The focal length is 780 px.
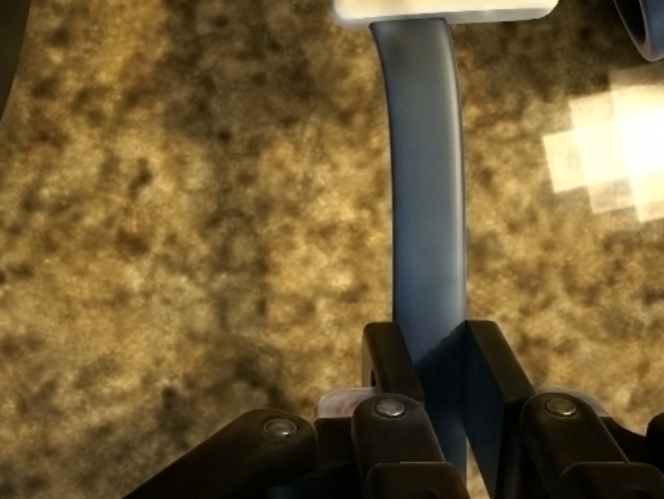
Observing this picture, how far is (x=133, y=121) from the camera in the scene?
0.240 meters

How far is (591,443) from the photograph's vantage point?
11.7 cm

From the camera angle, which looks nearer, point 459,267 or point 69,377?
point 459,267

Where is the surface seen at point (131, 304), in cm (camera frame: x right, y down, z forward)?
(-6.2, 1.7, 23.9)

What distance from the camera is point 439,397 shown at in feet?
0.551

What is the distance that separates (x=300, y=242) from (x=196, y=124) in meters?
0.048

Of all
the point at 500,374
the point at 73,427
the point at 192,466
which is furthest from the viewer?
the point at 73,427

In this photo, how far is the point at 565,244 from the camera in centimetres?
24.5

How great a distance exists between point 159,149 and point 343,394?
0.418ft

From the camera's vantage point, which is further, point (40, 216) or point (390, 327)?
point (40, 216)

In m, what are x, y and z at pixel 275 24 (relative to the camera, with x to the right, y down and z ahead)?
(-0.018, -0.069, 0.243)

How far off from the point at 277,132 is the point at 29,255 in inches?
3.35

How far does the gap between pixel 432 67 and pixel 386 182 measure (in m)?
0.076

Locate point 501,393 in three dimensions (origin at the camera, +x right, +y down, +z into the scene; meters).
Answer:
(0.029, 0.025, 0.137)

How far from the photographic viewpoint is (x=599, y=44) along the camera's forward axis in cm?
24.7

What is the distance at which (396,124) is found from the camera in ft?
0.555

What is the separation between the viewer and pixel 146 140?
0.788 ft

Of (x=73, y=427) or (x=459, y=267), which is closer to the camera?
(x=459, y=267)

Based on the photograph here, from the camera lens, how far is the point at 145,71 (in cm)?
24.1

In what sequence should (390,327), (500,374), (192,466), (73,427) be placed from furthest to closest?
(73,427) → (390,327) → (500,374) → (192,466)

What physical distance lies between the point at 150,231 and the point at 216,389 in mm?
53

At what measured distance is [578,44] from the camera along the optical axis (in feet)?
0.808
